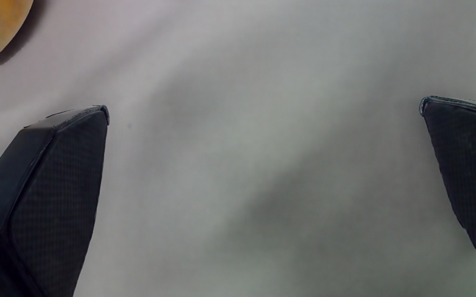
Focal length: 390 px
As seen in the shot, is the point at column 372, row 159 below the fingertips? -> Yes.
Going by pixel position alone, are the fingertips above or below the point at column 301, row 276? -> Above.
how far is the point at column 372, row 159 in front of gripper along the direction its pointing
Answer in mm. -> 7
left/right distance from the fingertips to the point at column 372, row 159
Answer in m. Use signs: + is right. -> +0.036
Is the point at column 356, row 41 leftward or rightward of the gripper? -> right
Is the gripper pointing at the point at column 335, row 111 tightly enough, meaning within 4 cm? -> Yes.
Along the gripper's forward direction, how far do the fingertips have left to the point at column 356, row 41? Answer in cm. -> 3.5
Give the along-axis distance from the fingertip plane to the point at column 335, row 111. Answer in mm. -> 18
